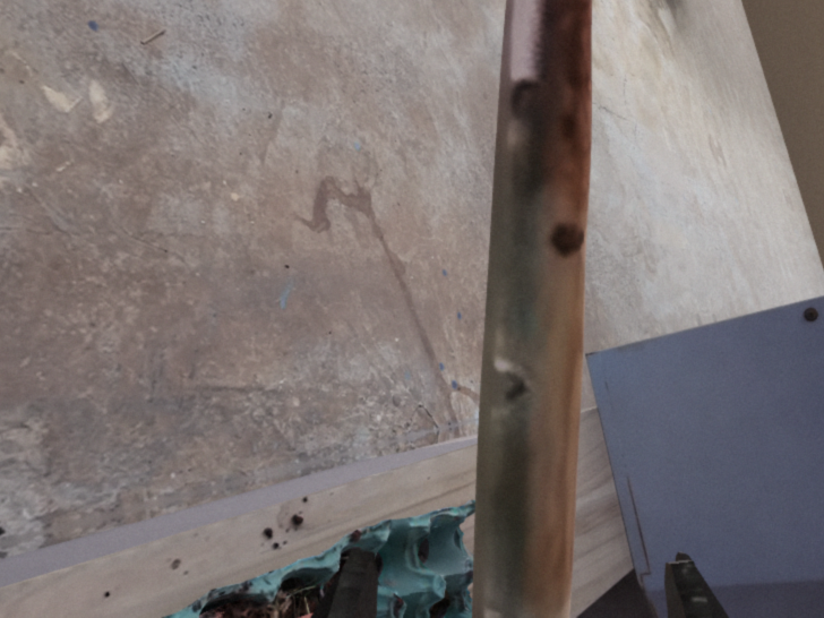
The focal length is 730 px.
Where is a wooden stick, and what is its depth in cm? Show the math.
Position in the image: (549, 246)
Opposite edges: (486, 289), (584, 294)
Size in the image = sqrt((584 - 486)**2 + (294 - 289)**2) = 98 px
Actual size ~ 1.9 cm
Depth = focal length * actual size / size in the image = 730 * 1.9 / 98 = 14.2 cm
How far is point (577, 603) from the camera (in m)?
0.81
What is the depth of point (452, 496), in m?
0.67
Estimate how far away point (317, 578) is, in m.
0.47
